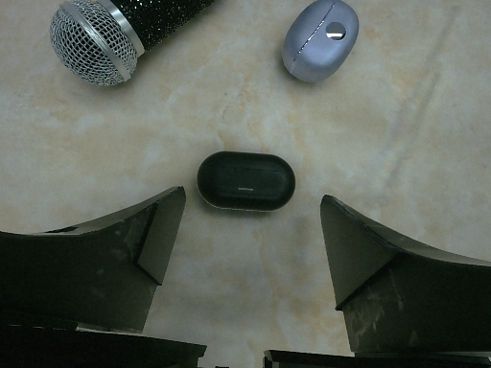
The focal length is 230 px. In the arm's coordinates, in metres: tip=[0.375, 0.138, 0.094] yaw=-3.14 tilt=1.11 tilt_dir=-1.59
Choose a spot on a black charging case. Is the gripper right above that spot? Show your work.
Black charging case: at (233, 183)
Where the gripper would land: (251, 191)
Gap right in the image ≈ -0.012 m
Gap up in the image ≈ 0.004 m
Image right, in the arm's axes = (cos(yaw), sin(yaw)) = (cos(-3.14), sin(-3.14)) = (-1.000, -0.002)
Image up, in the arm's axes = (-sin(yaw), cos(yaw)) = (0.002, -1.000)
Move = gap right · image right + gap up · image up = -0.012 · (-1.000, -0.002) + 0.004 · (0.002, -1.000) = (0.012, -0.004) m
Target = tip + move = (0.375, 0.138) + (0.012, -0.004) = (0.387, 0.134) m
Distance to move = √(0.012² + (-0.004)²) = 0.013 m
Lined up (within 0.02 m)? 0.013 < 0.02, so yes
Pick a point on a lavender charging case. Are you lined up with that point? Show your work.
Lavender charging case: at (315, 43)
Where the gripper would land: (251, 191)
Gap right in the image ≈ 0.040 m
Gap up in the image ≈ 0.107 m
Image right, in the arm's axes = (cos(yaw), sin(yaw)) = (cos(-3.14), sin(-3.14)) = (-1.000, -0.002)
Image up, in the arm's axes = (-sin(yaw), cos(yaw)) = (0.002, -1.000)
Move = gap right · image right + gap up · image up = 0.040 · (-1.000, -0.002) + 0.107 · (0.002, -1.000) = (-0.040, -0.107) m
Target = tip + move = (0.375, 0.138) + (-0.040, -0.107) = (0.335, 0.031) m
Distance to move = √((-0.040)² + (-0.107)²) = 0.114 m
Lined up (within 0.02 m)? 0.114 ≥ 0.02, so no
